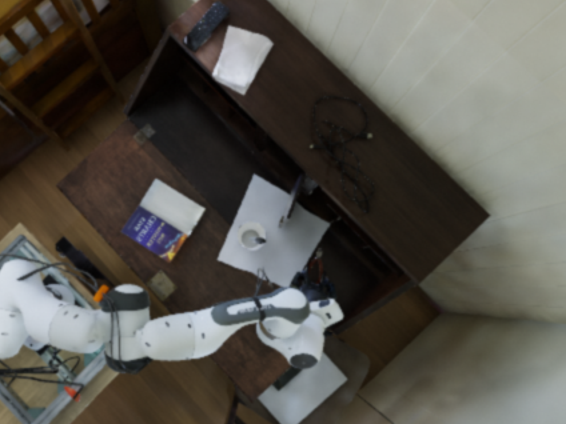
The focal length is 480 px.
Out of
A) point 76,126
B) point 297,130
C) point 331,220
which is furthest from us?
point 76,126

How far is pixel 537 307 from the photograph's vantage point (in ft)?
5.470

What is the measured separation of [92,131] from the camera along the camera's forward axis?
2372mm

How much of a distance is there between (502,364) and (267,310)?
0.909m

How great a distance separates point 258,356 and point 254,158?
64.5cm

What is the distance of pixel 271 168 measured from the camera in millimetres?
1614

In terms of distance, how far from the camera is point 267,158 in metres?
1.617

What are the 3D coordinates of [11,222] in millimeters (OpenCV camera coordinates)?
(-1368, 49, 2251)

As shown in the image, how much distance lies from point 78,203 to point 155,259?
325mm

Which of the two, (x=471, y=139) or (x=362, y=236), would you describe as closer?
(x=471, y=139)

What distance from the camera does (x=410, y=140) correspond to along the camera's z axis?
4.639 ft

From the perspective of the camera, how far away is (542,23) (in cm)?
88.6

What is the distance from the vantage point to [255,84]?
1.388 m

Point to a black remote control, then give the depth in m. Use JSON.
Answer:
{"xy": [204, 27], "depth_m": 1.371}

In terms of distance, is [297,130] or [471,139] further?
[297,130]

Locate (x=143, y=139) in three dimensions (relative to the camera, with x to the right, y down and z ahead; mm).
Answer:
(-474, -245, 1583)

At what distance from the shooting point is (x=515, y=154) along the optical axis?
46.58 inches

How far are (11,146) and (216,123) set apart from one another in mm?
1162

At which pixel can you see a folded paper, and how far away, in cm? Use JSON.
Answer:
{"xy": [234, 56], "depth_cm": 139.1}
